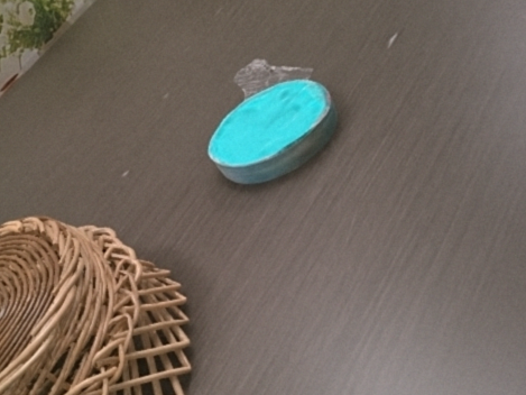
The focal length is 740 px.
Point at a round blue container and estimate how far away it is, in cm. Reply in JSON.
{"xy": [241, 152], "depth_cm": 48.8}
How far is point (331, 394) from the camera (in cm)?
33.0
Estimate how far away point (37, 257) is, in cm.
41.0
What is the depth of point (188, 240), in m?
0.48
